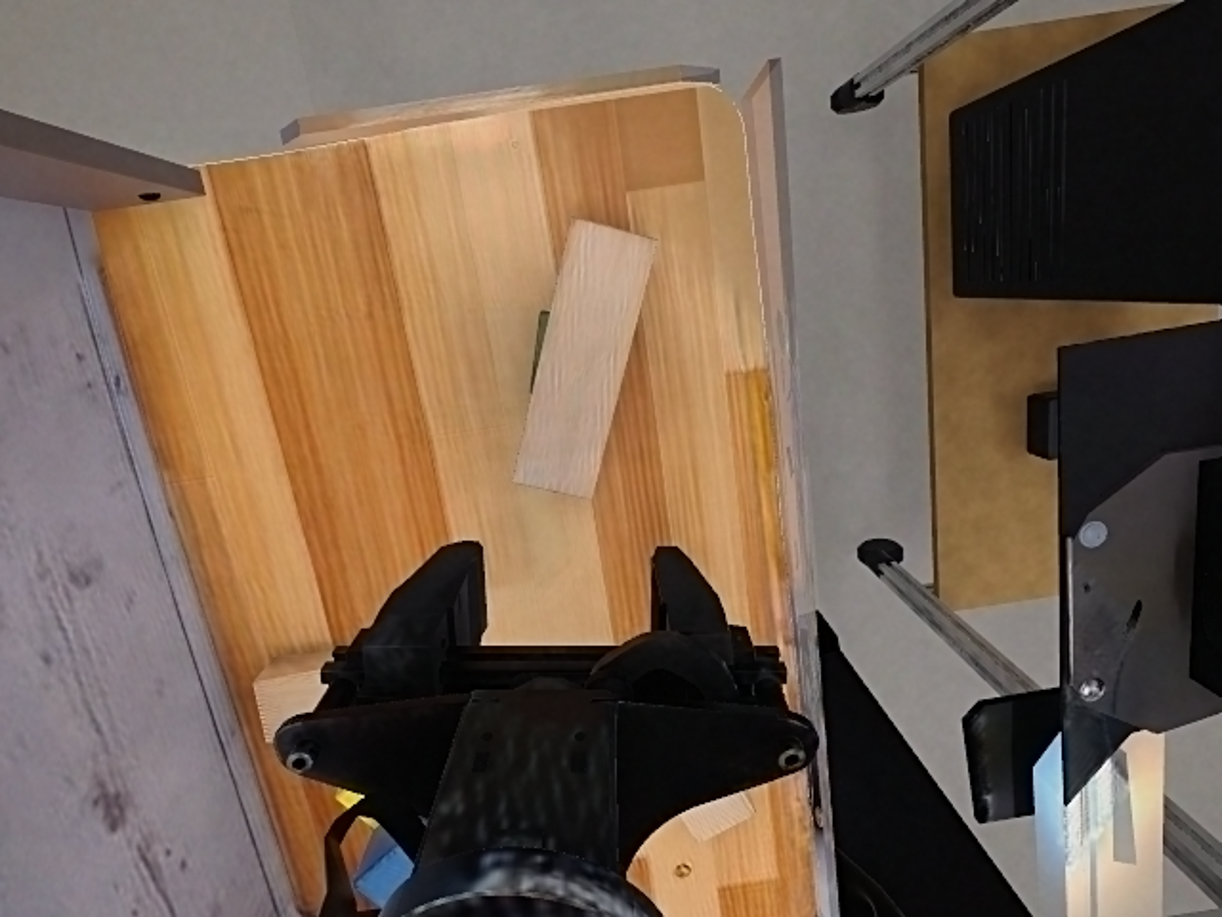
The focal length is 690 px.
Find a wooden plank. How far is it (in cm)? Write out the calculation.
Location: (566, 404)
Endpoints: (549, 490), (615, 227)
Apparent size = √((615 - 549)² + (490 - 227)²) = 271 px
Actual size ≈ 9.0 cm
Depth = focal length × actual size / apparent size = 690 × 9.0 / 271 = 22.9 cm
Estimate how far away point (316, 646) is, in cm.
29.9
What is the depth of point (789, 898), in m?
0.34
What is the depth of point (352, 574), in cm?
29.2
